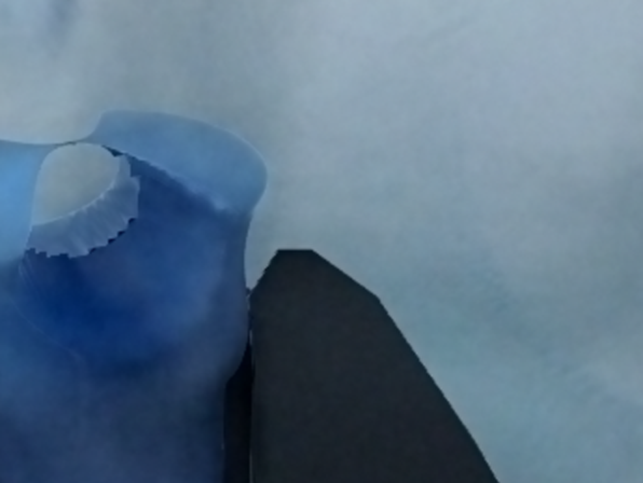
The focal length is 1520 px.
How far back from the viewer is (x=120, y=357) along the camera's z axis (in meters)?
0.090

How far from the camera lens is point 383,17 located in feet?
0.689

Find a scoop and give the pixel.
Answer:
[112, 325]

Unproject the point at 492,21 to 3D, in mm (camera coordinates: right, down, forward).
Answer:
(24, -30, 212)

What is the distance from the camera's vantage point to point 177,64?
0.690 feet

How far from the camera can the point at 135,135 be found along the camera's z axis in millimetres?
98

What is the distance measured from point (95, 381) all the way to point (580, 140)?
0.468 feet

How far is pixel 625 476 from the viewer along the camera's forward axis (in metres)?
0.195

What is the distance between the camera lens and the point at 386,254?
0.721 feet

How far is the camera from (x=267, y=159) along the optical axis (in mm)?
217

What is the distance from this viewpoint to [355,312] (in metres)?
0.104

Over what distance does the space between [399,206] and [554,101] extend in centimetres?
2.6

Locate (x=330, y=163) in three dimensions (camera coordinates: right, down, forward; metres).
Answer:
(0.001, -0.011, 0.219)

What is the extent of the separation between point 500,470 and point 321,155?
5.3 centimetres
